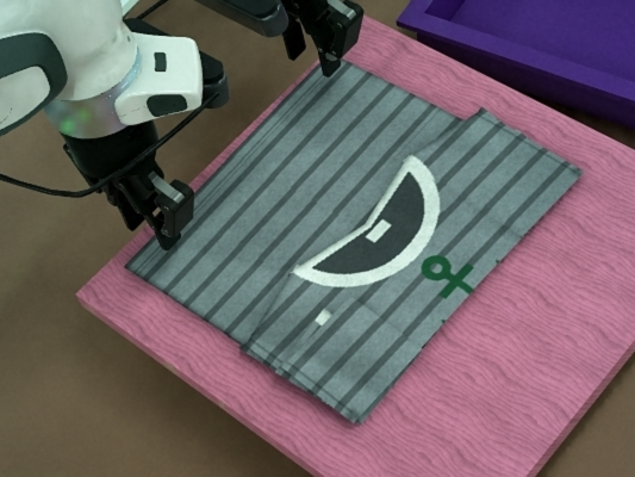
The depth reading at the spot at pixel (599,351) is 1113 mm.
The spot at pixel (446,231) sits 1198 mm from the camera.
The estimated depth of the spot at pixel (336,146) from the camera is 1284 mm.
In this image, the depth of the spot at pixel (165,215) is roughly 1145 mm.
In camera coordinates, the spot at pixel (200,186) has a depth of 1289 mm.
